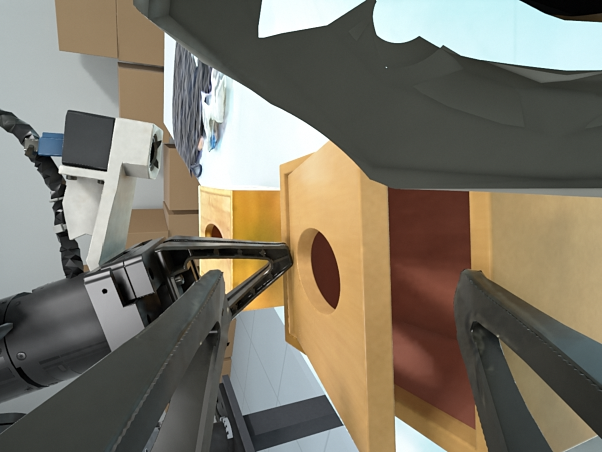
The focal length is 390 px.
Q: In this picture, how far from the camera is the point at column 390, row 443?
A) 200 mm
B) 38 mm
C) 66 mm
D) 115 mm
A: D)
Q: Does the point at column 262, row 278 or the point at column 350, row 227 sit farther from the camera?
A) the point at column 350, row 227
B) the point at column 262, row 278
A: B)
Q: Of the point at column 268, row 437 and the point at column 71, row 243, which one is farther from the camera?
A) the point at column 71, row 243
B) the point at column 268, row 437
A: B)
